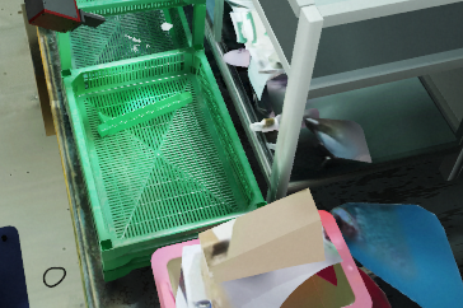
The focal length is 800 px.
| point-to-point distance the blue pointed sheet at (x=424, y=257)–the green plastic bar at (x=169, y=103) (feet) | 1.8 |
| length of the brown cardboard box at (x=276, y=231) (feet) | 0.6 |
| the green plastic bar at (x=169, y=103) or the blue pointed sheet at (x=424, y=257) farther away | green plastic bar |
